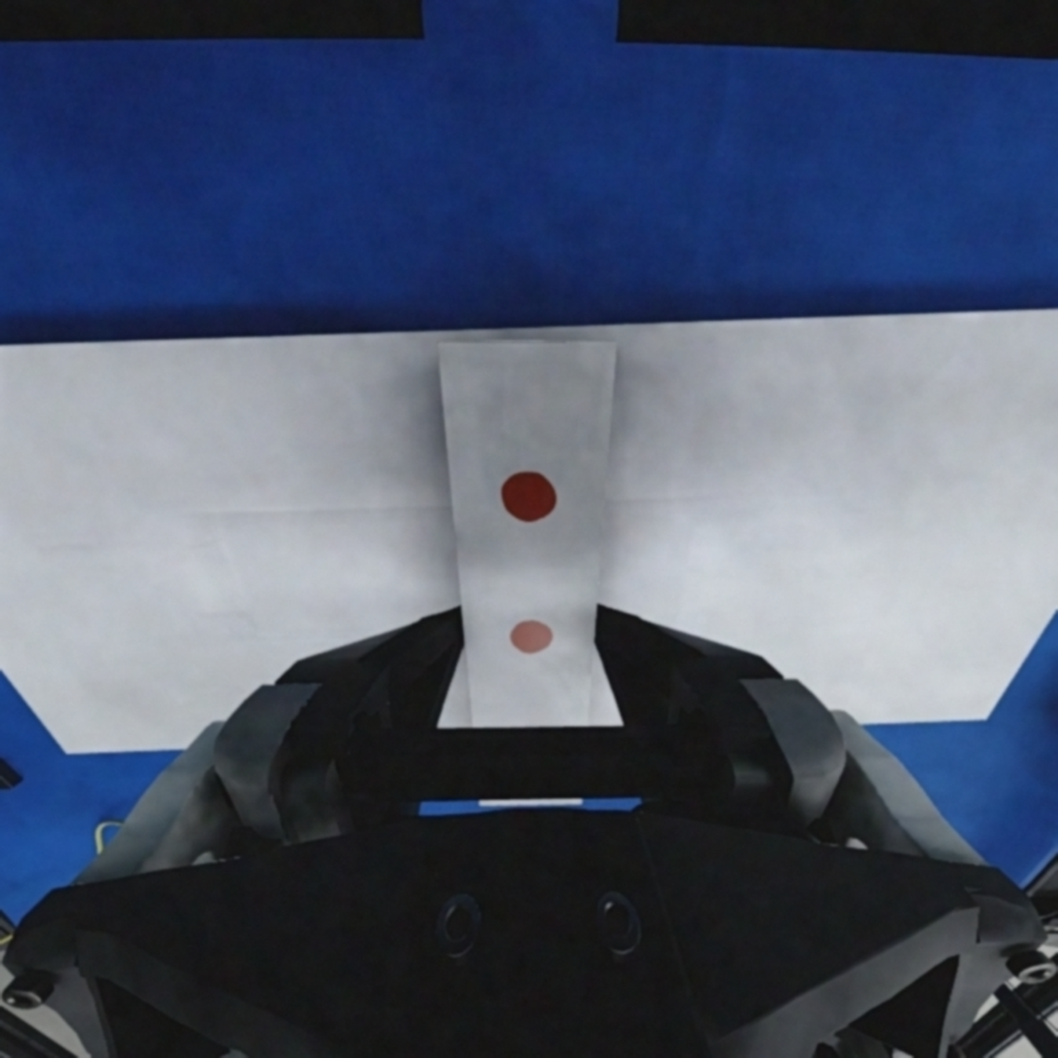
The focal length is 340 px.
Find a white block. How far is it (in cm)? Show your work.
Position in the image: (528, 598)
Edge pixels: (454, 533), (602, 533)
Size in pixels = 602 - 454 = 148 px
True size ~ 5.4 cm
Distance = focal length * true size / size in pixels = 340 * 5.4 / 148 = 12.4 cm
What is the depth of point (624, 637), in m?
0.114
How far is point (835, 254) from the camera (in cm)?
13.6
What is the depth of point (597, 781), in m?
0.074
